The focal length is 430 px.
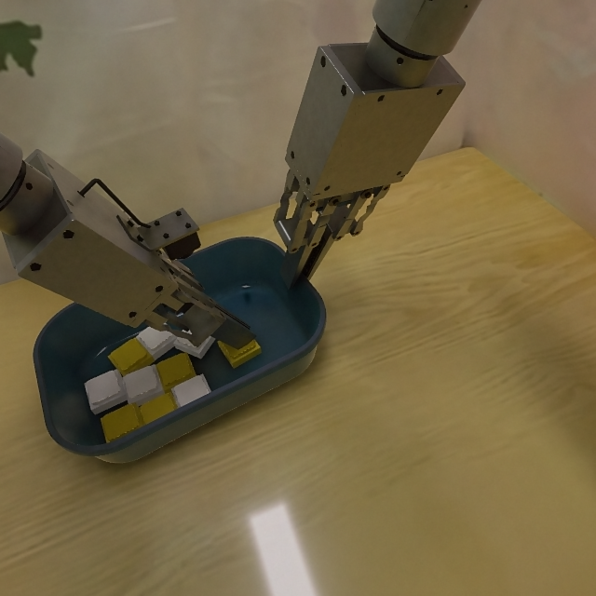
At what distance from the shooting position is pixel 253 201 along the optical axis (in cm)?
56.6

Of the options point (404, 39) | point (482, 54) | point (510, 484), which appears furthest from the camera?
point (482, 54)

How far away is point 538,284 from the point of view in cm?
46.5

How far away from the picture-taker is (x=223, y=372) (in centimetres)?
41.5

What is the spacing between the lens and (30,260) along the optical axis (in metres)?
0.21

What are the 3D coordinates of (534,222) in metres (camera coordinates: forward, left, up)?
(0.528, -0.287, 0.092)

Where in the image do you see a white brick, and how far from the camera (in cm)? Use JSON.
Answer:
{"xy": [98, 396], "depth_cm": 39.0}

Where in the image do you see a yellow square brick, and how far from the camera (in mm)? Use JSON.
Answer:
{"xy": [248, 351], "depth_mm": 416}

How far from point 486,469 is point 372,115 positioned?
283mm

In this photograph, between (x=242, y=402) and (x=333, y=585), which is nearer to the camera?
(x=333, y=585)

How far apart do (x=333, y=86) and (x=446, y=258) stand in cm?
31.5

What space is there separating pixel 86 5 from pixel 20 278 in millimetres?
312

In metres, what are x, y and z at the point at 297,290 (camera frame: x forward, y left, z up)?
(0.426, 0.000, 0.008)

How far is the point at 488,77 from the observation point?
1.779 feet

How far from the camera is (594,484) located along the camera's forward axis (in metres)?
0.33

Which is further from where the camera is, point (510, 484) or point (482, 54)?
point (482, 54)

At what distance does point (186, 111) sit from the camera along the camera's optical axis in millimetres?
444

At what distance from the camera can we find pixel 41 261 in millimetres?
213

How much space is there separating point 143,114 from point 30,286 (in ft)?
0.81
